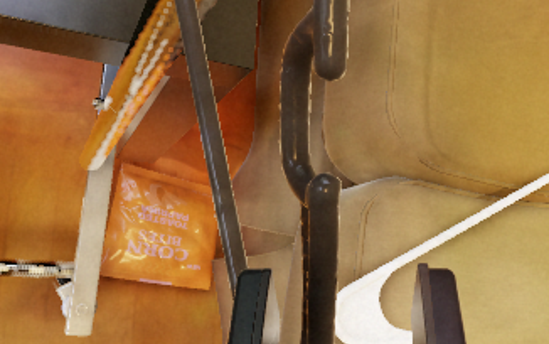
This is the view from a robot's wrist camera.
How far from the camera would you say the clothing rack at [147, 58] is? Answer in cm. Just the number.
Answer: 30.8
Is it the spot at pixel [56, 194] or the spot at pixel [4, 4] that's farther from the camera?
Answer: spot at pixel [56, 194]
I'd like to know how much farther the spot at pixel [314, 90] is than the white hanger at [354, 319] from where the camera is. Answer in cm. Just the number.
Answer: 24.3
